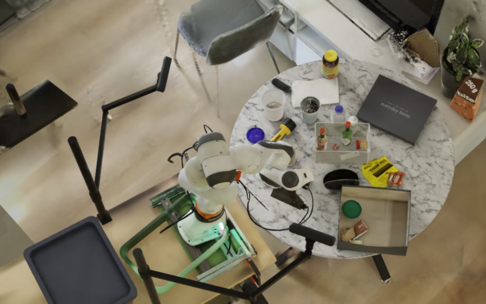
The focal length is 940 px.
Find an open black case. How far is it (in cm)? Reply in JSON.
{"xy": [344, 178], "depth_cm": 436.4}
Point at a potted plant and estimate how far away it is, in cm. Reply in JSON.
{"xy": [463, 60], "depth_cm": 434.0}
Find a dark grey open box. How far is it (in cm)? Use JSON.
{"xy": [381, 203], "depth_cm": 429.9}
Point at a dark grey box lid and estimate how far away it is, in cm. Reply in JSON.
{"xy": [404, 123], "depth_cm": 445.4}
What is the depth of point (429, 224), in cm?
502.5
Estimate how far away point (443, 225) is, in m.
5.02
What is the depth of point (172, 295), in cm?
405.6
